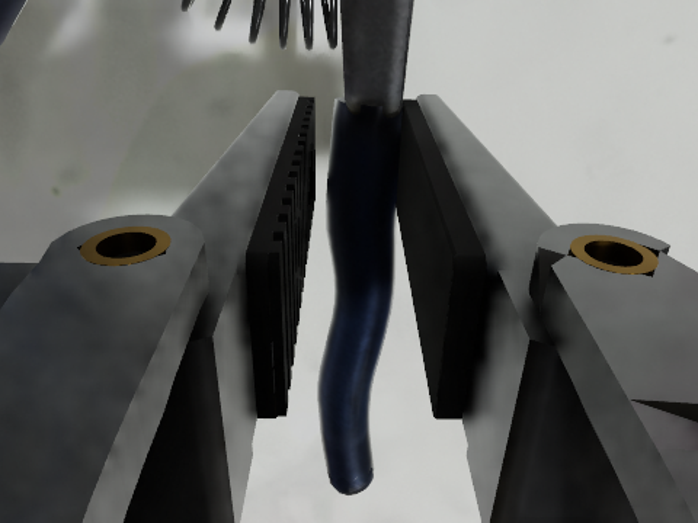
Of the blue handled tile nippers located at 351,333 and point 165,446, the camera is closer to point 165,446.
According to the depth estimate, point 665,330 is 3 centimeters from the camera.
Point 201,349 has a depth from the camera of 4 centimeters.
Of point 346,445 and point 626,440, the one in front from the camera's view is point 626,440.
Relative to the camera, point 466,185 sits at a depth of 6 centimeters.
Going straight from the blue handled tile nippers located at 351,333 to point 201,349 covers 8 centimeters.
